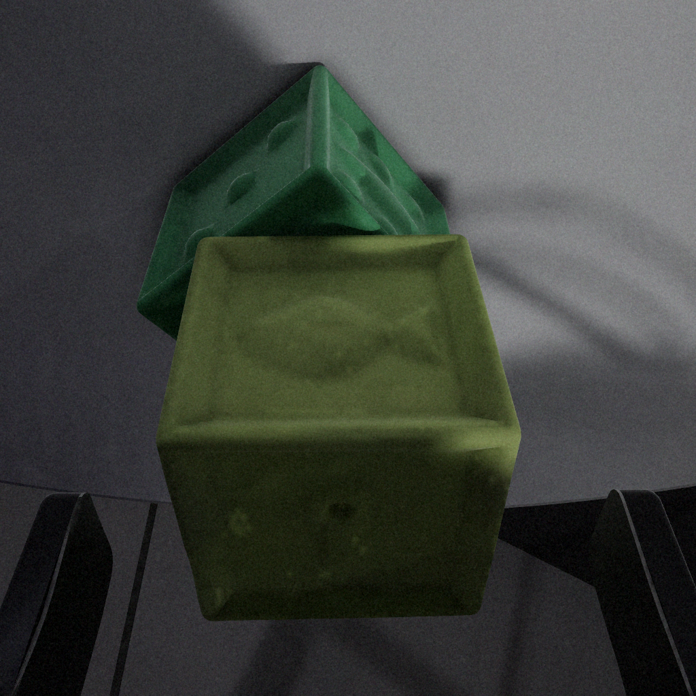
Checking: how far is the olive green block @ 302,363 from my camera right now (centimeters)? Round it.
roughly 12 cm
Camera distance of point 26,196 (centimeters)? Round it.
roughly 20 cm
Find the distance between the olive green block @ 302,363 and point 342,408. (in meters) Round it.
roughly 0.01 m
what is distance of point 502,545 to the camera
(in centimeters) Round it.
roughly 161 cm
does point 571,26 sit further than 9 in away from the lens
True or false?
false
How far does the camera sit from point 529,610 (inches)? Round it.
roughly 60 in
